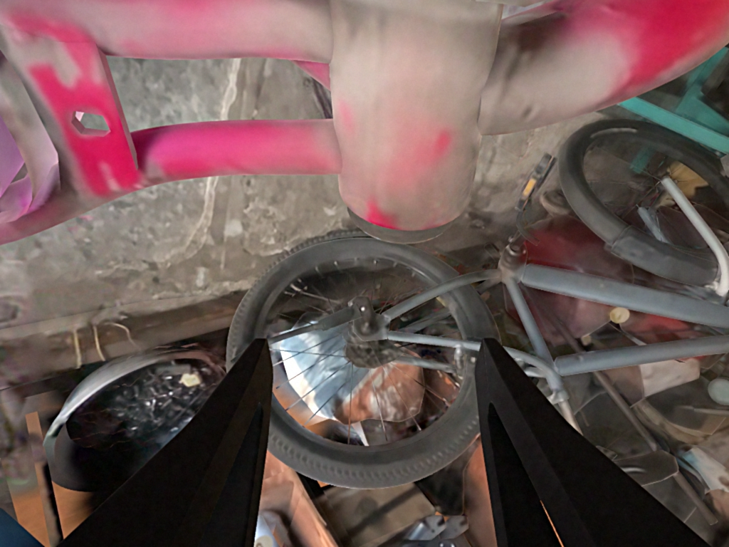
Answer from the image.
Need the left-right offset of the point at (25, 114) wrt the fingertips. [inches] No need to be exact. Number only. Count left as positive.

3

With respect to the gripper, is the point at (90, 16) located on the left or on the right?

left

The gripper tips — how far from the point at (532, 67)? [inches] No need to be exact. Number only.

3

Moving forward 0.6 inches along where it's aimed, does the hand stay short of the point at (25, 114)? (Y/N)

Y.

